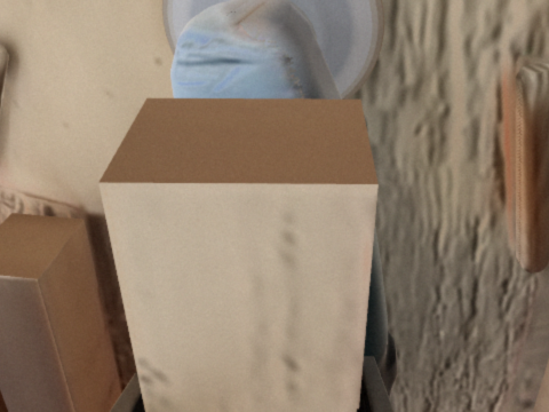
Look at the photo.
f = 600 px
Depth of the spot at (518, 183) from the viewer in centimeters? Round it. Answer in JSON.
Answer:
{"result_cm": 28}
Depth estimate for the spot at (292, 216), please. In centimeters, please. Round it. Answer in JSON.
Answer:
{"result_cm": 12}
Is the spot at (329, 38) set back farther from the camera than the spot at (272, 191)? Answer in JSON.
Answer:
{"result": true}
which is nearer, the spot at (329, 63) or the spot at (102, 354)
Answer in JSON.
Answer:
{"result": "spot at (329, 63)"}
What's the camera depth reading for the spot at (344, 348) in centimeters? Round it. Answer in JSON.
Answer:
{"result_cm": 14}
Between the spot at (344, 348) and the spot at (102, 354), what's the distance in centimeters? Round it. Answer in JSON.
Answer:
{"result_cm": 27}
